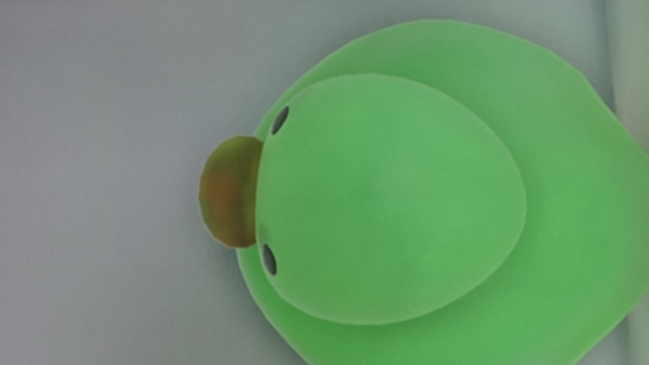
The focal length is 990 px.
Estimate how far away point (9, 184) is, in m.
0.140
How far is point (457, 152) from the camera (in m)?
0.090
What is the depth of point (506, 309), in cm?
11.3
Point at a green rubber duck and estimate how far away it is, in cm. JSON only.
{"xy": [502, 234], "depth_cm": 9.3}
